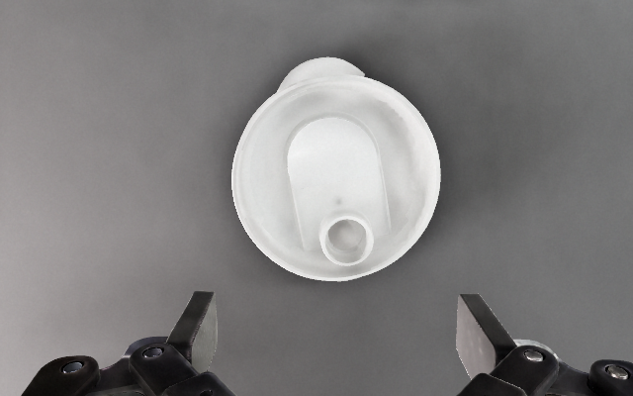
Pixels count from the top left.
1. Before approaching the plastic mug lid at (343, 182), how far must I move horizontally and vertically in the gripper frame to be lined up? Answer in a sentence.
The alignment correction needed for the plastic mug lid at (343, 182) in the end effector's frame is 5 mm to the right and 38 mm up.
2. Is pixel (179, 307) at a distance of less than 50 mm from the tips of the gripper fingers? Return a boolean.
False
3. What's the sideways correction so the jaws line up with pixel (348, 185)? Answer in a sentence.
The lateral move that lines the hand up with pixel (348, 185) is 7 mm to the right.
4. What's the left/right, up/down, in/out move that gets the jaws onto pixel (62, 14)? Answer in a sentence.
Expressed in the hand's own frame, the displacement to pixel (62, 14) is 113 mm to the left, 107 mm up and 47 mm forward.
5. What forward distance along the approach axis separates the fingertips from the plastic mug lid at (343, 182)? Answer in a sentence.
In the gripper's forward direction, the gap from the tips to the plastic mug lid at (343, 182) measures 35 mm.
